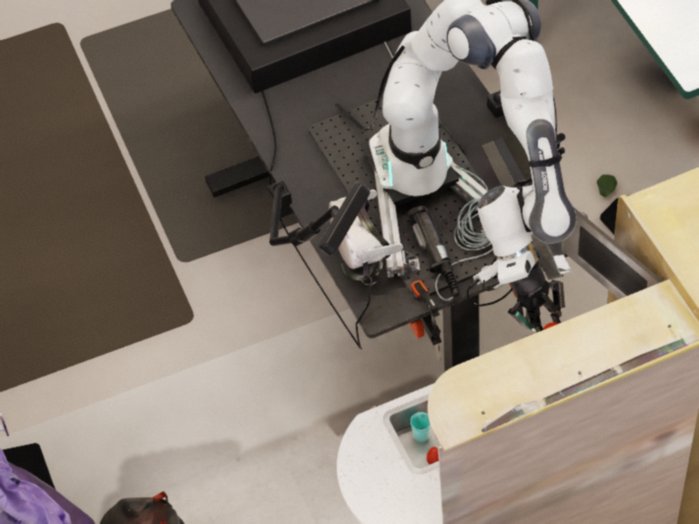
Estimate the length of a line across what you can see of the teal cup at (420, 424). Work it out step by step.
True span ≈ 7.0 cm
Opposite edges: (417, 412), (424, 441)
Span in pixels = sqrt((424 - 417)^2 + (441 - 412)^2) = 30 px
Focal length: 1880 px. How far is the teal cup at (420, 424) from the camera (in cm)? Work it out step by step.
Distance from the camera = focal length * true span / span in pixels = 1880 * 7.0 / 30 = 438.7 cm
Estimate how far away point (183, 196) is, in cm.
549.4
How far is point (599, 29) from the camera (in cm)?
580.7
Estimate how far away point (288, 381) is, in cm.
509.9
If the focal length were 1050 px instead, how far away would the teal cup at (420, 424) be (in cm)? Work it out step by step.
Distance from the camera = focal length * true span / span in pixels = 1050 * 7.0 / 30 = 245.0 cm
